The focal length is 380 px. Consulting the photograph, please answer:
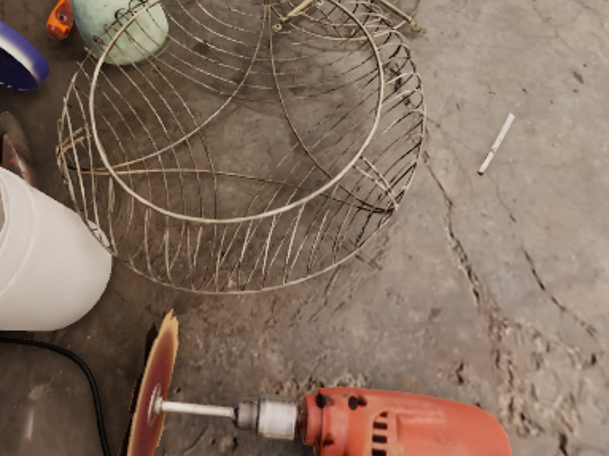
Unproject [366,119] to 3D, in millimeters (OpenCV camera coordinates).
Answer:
(74, -141, 466)

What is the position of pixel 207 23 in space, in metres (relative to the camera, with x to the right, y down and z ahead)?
(-0.142, -0.300, 0.496)

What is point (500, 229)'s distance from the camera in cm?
43.8

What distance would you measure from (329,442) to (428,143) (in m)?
0.326

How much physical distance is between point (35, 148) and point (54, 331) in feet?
0.739

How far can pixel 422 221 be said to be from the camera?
436mm

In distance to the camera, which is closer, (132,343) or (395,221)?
(132,343)

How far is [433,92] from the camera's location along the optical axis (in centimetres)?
47.9

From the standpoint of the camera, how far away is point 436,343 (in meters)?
0.406

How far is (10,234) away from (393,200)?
0.967 feet

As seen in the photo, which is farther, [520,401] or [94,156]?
[94,156]

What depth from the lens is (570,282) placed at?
1.401 ft

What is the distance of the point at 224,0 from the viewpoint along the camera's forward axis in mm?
507

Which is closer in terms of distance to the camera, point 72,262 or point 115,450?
point 72,262

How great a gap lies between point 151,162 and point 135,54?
16.1cm

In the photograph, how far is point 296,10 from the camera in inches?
18.83

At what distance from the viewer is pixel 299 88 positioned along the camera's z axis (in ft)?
1.554

